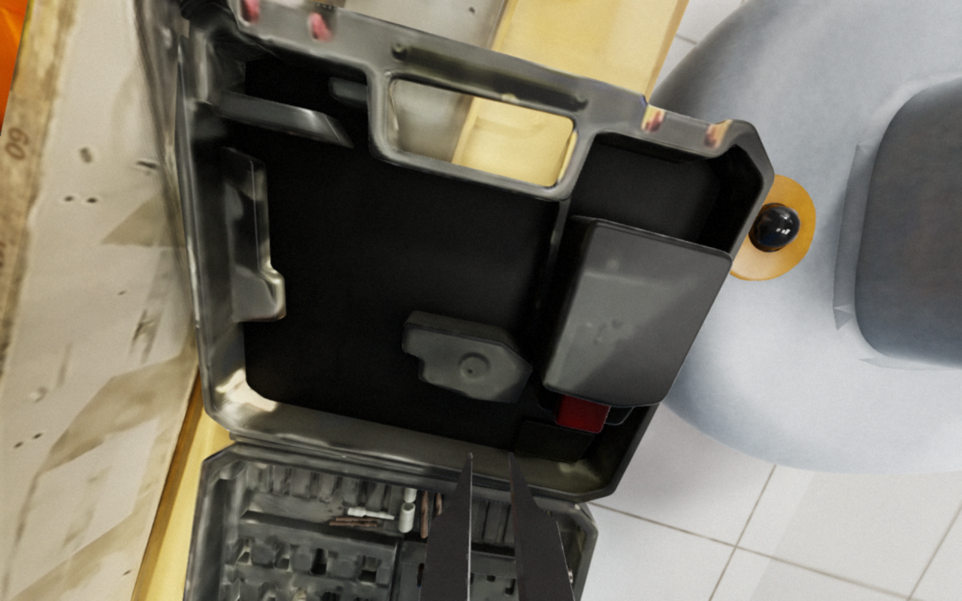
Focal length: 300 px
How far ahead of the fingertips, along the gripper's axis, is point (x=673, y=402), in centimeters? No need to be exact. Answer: About 19 centimeters.
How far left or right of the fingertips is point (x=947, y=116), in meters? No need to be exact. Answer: 0.34 meters right or so.
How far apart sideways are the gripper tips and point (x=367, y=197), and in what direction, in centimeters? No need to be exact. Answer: I'd say 8 centimeters left.
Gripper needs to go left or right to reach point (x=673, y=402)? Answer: Right, as far as I can tell.
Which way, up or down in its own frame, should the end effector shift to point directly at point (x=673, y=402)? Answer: Move down.
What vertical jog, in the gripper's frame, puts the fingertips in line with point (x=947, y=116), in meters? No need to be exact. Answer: You'd move 0.16 meters up.
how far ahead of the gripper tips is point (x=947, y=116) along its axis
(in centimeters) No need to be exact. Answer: 15 centimeters in the pointing direction.
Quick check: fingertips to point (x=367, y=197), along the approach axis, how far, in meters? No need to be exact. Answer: About 0.10 meters.
